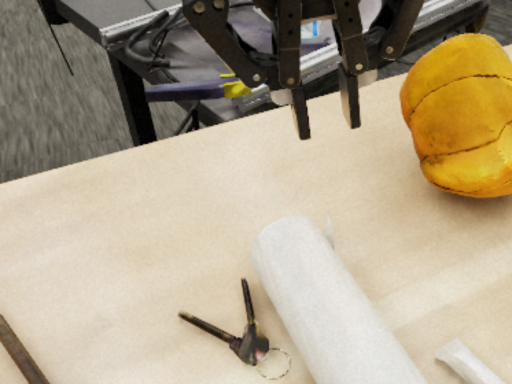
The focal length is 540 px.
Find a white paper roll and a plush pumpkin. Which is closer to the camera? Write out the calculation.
White paper roll: pixel (327, 314), depth ~ 32.3 cm
Plush pumpkin: pixel (457, 143), depth ~ 41.1 cm
Depths: 32.3 < 41.1
Answer: white paper roll
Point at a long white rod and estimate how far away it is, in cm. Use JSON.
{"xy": [478, 380], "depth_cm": 33.6}
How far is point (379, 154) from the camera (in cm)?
52.5
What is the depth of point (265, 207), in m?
0.466
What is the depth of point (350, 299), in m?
0.332
